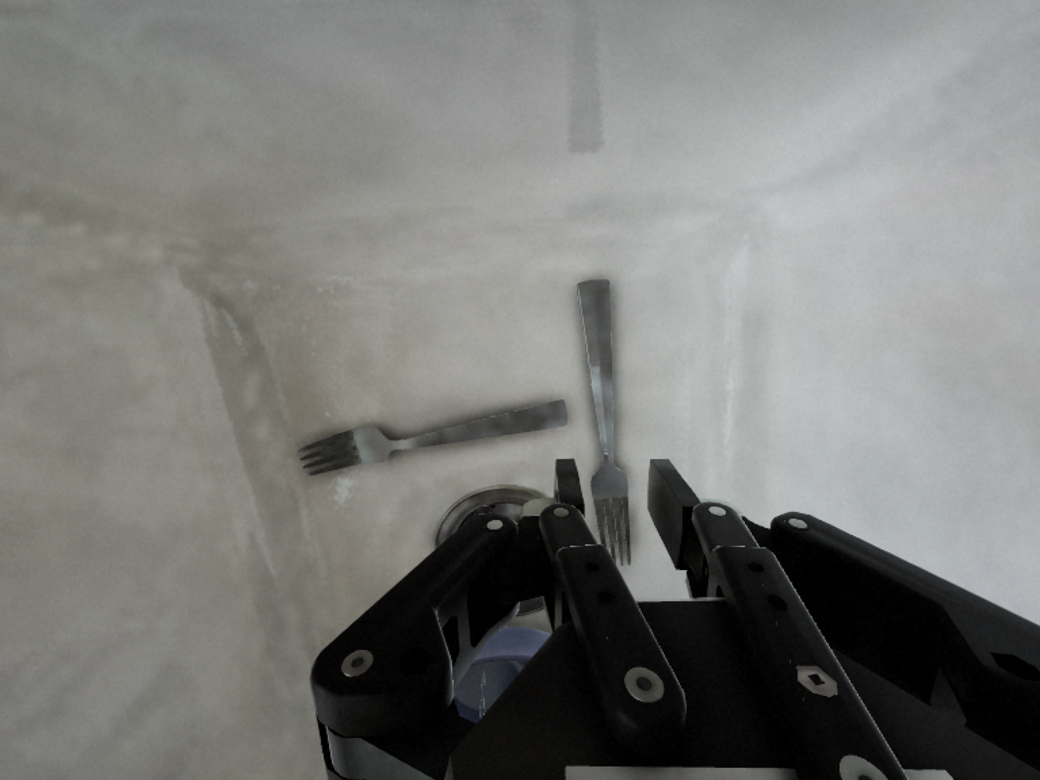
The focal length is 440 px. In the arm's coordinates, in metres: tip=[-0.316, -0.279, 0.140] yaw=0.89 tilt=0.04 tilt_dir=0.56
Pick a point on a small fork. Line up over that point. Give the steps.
Small fork: at (542, 416)
Where the gripper would land: (565, 389)
Offset right in the image ≈ -0.016 m
Offset up in the image ≈ -0.017 m
Image right, in the arm's axes = (cos(yaw), sin(yaw)) = (cos(0.89), sin(0.89)) = (0.629, 0.777)
Image up, in the arm's axes = (-sin(yaw), cos(yaw)) = (-0.777, 0.629)
Move = offset right × image right + offset up × image up = -0.016 × (0.629, 0.777) + (-0.017) × (-0.777, 0.629) = (0.003, -0.023) m
Goal = tip + move = (-0.316, -0.279) + (0.003, -0.023) = (-0.313, -0.302) m
Distance to move = √(0.003² + (-0.023)²) = 0.023 m
Already lined up (within 0.02 m)? 0.023 ≥ 0.02, so no
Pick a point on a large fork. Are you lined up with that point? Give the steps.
Large fork: at (614, 489)
Where the gripper would land: (565, 389)
Offset right in the image ≈ 0.036 m
Offset up in the image ≈ -0.076 m
Image right, in the arm's axes = (cos(yaw), sin(yaw)) = (cos(0.89), sin(0.89)) = (0.629, 0.777)
Image up, in the arm's axes = (-sin(yaw), cos(yaw)) = (-0.777, 0.629)
Move = offset right × image right + offset up × image up = 0.036 × (0.629, 0.777) + (-0.076) × (-0.777, 0.629) = (0.082, -0.020) m
Goal = tip + move = (-0.316, -0.279) + (0.082, -0.020) = (-0.234, -0.299) m
Distance to move = √(0.082² + (-0.020)²) = 0.084 m
Lined up (within 0.02 m)? 0.084 ≥ 0.02, so no
